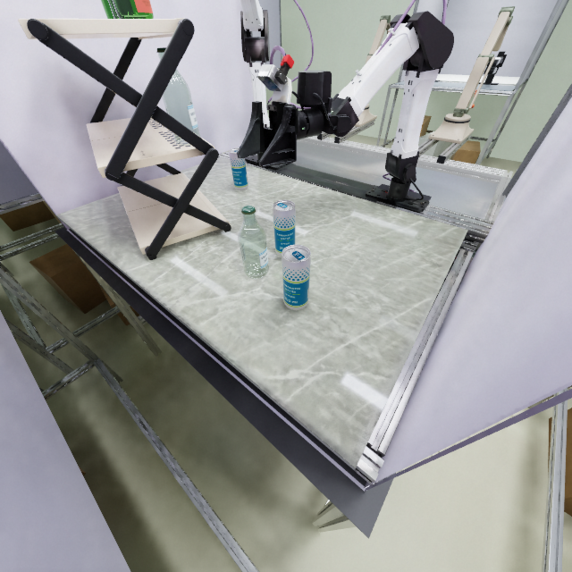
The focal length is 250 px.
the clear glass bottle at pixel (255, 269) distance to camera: 22.3 inches.
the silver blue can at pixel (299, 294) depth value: 19.1 inches.
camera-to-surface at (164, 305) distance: 21.4 inches.
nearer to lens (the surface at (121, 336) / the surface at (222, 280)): The surface at (222, 280).
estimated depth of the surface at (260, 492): 40.7 inches.
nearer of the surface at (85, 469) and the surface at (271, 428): The surface at (271, 428).
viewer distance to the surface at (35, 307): 36.9 inches.
